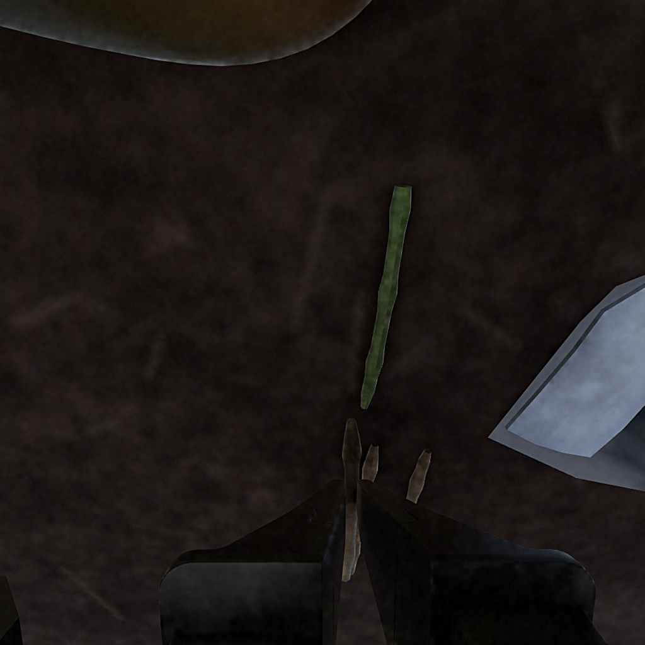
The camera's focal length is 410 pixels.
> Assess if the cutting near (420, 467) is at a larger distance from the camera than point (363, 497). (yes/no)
Yes.
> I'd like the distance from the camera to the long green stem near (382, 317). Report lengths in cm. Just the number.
14.4
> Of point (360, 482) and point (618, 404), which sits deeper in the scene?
point (618, 404)
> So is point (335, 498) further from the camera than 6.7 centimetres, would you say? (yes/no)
Yes.
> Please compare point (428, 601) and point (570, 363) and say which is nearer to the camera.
point (428, 601)
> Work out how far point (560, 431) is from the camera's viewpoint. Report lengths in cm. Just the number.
16.9
